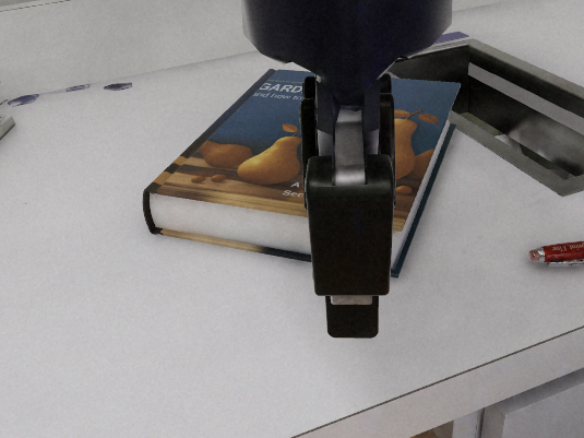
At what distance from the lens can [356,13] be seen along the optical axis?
0.202 metres

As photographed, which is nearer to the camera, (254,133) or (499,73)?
(254,133)

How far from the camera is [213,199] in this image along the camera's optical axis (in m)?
0.462

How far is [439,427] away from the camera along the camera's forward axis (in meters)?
0.448

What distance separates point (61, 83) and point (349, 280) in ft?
2.117

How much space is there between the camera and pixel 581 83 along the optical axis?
0.690 metres

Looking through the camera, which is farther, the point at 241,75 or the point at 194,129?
the point at 241,75

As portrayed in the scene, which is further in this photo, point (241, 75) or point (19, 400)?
point (241, 75)

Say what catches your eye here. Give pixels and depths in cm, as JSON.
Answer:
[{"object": "red pen", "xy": [574, 250], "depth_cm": 43.5}]

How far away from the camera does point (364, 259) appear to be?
0.222 m

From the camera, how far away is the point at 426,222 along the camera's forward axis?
49.3 cm

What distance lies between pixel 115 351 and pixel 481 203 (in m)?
0.293

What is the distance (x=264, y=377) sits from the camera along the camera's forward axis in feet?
1.227

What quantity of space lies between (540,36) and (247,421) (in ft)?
2.196

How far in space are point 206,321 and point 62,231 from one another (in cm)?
17.1

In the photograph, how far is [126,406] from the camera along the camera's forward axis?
36.2 cm

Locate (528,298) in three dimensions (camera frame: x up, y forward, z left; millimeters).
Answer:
(-50, 415, -149)

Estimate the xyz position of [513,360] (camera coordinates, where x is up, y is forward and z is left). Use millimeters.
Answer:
(-82, 382, -128)
